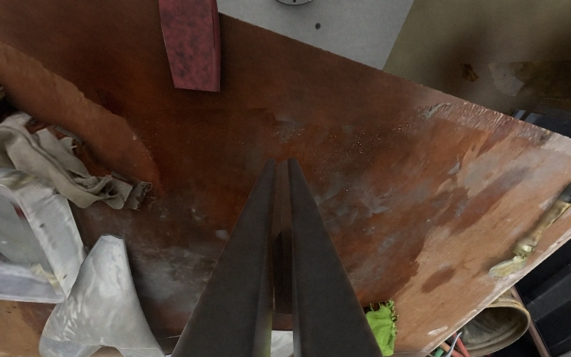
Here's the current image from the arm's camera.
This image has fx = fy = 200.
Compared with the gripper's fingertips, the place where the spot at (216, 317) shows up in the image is lower.
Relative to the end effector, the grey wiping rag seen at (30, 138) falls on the left.
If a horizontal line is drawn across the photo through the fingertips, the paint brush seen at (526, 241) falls below it.
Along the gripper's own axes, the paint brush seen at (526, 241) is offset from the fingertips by 35 cm to the right, 15 cm down and 15 cm forward.
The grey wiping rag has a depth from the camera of 19 cm.
